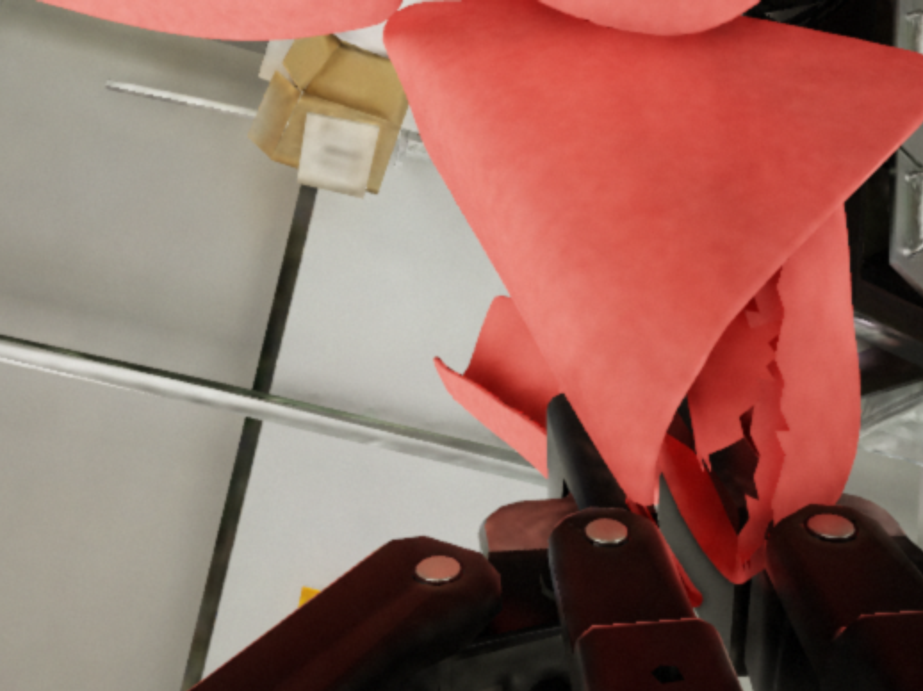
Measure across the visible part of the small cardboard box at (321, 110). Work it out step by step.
Real size: about 20.8 cm
Edge pixels: (267, 87), (395, 142)
Size in pixels = sqrt((395 - 267)^2 + (142 - 87)^2) = 139 px
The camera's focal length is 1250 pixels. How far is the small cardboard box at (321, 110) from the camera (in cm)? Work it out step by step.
Depth = focal length * real size / size in pixels = 1250 * 20.8 / 139 = 187.1 cm
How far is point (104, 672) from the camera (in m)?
1.993
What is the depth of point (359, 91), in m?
1.853
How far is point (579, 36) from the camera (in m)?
0.145
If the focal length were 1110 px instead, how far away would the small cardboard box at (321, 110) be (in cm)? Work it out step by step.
Depth = focal length * real size / size in pixels = 1110 * 20.8 / 139 = 166.1 cm
